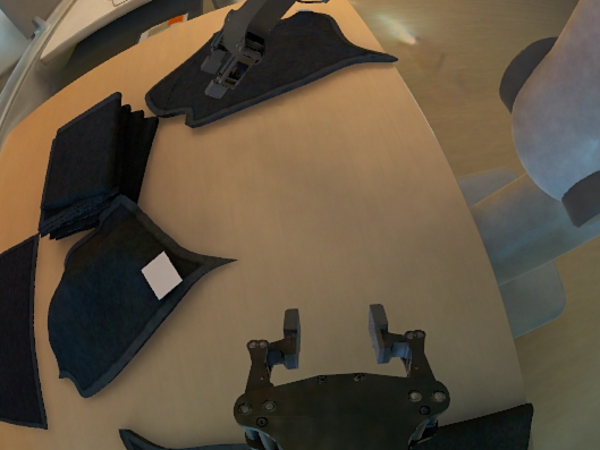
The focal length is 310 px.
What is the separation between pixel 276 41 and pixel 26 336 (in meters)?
0.593

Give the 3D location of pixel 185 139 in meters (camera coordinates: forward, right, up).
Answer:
(0.380, -0.151, 0.113)

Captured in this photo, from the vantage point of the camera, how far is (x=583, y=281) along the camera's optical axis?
832 millimetres

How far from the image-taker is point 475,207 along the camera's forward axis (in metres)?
0.535

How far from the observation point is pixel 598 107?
122 millimetres

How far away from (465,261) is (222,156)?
0.957 ft

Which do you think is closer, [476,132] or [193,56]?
[193,56]

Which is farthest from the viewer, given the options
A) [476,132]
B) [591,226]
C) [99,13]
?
[476,132]

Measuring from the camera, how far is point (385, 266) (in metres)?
0.280

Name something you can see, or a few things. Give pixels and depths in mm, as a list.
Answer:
- black towel (152, 276): 286 mm
- folded black cloth (84, 139): 344 mm

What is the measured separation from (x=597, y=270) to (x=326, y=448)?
1.412 meters

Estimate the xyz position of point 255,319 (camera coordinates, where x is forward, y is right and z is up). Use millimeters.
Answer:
(283, -43, -89)

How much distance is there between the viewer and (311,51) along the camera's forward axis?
0.390 metres

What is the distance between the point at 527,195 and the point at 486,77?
1.205 meters

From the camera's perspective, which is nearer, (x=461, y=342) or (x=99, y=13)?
(x=461, y=342)

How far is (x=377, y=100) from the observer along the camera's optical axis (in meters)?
0.351

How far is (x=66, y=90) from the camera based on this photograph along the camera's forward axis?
1.744ft

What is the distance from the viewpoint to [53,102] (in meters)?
0.528
